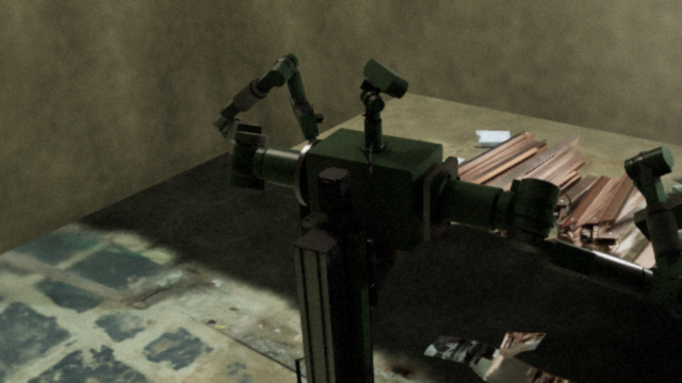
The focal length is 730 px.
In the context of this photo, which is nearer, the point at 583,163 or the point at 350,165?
the point at 350,165

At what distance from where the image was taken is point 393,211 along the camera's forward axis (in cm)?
161.0

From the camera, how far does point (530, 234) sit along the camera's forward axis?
1.483 metres

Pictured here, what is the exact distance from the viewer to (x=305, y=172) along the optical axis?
1.734 meters

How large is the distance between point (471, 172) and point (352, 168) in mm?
872

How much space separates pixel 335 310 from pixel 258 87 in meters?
0.775

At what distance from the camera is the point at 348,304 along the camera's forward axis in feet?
5.295

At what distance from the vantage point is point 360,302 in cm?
159.8

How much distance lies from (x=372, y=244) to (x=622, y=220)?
882 mm

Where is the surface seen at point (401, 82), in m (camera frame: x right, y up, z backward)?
(0.126, 0.229, -1.541)

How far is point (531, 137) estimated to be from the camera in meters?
2.594

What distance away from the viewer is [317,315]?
1.568m

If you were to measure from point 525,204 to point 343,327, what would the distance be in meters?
0.473

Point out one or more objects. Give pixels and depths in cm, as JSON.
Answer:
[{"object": "white box", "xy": [489, 138], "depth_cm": 271.2}, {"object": "profile offcut", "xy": [516, 344], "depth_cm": 223.3}, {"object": "brown metal profile", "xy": [622, 193], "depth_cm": 213.6}]

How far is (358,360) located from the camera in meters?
1.677

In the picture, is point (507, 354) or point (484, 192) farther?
point (507, 354)

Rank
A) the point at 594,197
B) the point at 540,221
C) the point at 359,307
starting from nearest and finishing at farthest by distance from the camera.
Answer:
the point at 540,221 < the point at 359,307 < the point at 594,197

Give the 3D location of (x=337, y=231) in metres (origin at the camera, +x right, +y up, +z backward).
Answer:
(-0.008, -0.084, -1.548)
